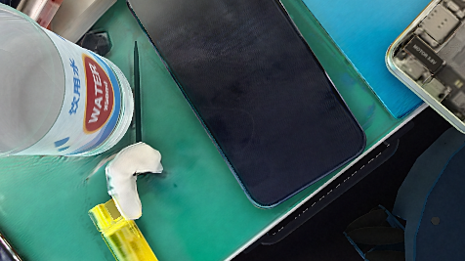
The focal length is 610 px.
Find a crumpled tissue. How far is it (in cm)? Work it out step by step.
Position in the image: (116, 182)
Edges: (116, 206), (145, 143)
Span in the image = √((145 − 116)² + (206 − 143)²) = 69 px
Physical span ≈ 4.3 cm
Distance from the camera = focal length × physical span / span in the image = 610 × 4.3 / 69 = 38.0 cm
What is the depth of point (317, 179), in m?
0.360
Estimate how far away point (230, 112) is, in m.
0.367
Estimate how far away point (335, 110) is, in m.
0.355
